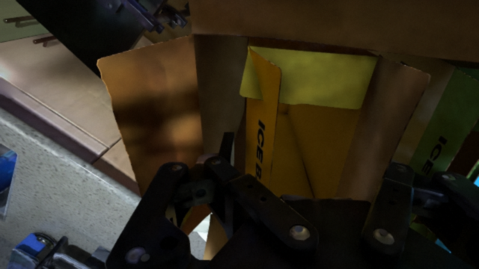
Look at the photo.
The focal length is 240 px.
(1) How far must the arm move sideways so the gripper is aligned with point [322, 137] in inches?
Solution: 1.4 in right
(2) Point [296, 107] within 4 in of the fingers' ends? Write 1 for yes and 0 for no.
Solution: 0
(3) How far is it, along the gripper's heading, from the fingertips to point [322, 137] in inches?
Solution: Approximately 1.2 in
(4) Could you estimate how far point [296, 112] is from the fingertips of the gripper in inches?
Solution: Approximately 5.6 in
